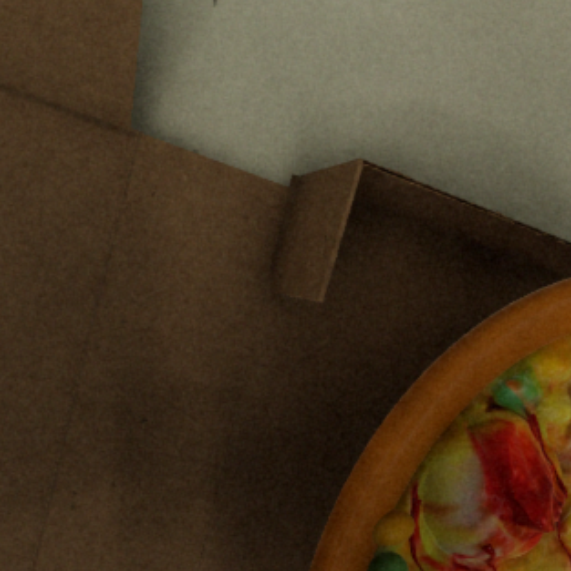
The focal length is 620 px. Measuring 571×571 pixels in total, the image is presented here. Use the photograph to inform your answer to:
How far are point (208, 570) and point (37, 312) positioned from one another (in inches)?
3.25

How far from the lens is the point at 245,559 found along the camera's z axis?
0.578 feet

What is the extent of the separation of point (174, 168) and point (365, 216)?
0.055 meters

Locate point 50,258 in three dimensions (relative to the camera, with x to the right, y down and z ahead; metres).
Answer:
(-0.052, -0.006, 0.155)

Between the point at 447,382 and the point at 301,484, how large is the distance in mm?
81

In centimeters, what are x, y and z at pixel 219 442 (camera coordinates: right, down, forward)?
(-1.7, 4.3, 17.2)

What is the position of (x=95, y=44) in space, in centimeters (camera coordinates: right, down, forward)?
(-3.9, -5.1, 14.8)

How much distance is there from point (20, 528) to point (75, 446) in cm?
2.2

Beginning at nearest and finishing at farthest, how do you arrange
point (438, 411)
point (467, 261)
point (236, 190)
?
point (438, 411) < point (236, 190) < point (467, 261)

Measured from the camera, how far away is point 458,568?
124 millimetres

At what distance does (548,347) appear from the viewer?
0.128 metres

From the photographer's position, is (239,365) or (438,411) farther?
(239,365)

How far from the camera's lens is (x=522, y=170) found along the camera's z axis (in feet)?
0.675

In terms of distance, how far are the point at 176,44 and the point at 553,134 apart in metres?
0.128

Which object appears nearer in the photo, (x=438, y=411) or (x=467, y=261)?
(x=438, y=411)

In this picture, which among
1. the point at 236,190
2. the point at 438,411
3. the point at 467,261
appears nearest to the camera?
the point at 438,411

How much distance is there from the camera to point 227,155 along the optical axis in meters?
0.172

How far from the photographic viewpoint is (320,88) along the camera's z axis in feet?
0.591

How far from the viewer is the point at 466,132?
0.197 metres

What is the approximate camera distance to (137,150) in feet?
0.525

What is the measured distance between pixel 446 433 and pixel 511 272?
101 mm

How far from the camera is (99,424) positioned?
6.30 inches
